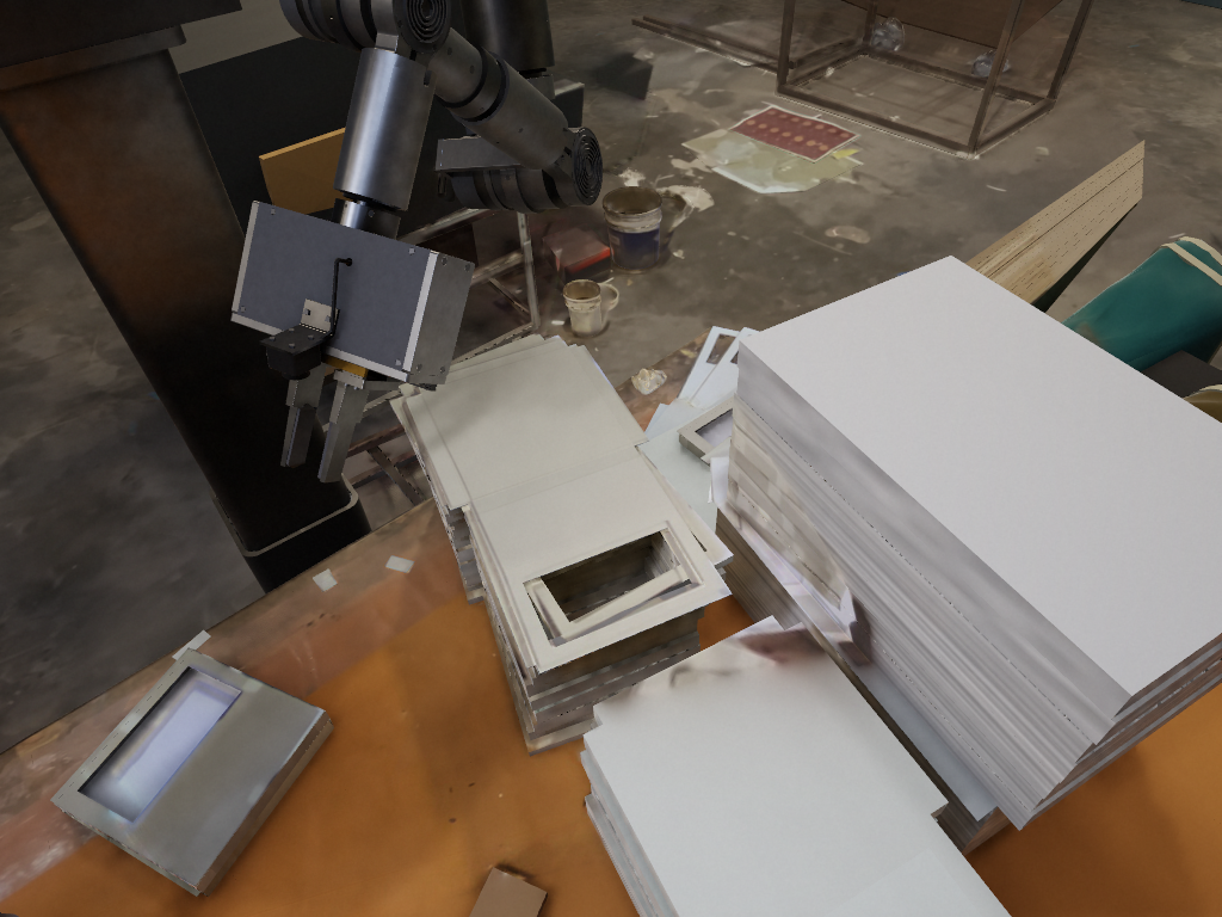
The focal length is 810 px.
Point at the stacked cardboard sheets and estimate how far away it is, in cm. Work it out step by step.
Position in the image: (555, 451)
Endpoints: (483, 540), (640, 455)
Size in pixels = sqrt((640 - 483)^2 + (540 - 455)^2) = 179 px
True size: about 13.2 cm
Depth = focal length * true size / size in pixels = 810 * 13.2 / 179 = 59.7 cm
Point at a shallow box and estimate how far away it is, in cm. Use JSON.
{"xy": [170, 779], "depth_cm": 56.6}
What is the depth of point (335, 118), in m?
1.751
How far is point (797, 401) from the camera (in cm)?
47.6
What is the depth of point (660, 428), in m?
0.828
